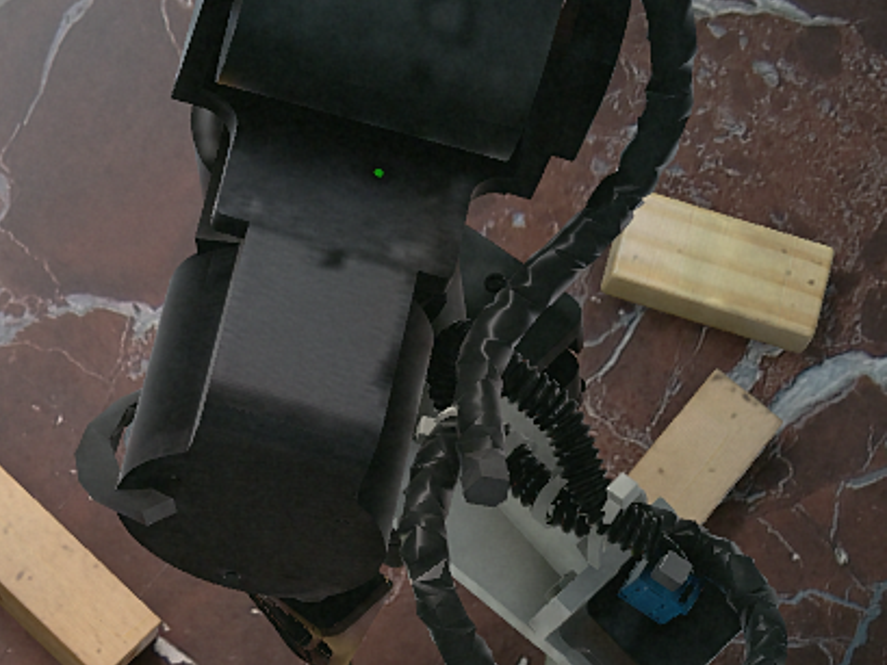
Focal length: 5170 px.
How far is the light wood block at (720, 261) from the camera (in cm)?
147.0
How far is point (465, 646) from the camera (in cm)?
110.9
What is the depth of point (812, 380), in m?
1.457
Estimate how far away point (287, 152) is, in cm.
114.2
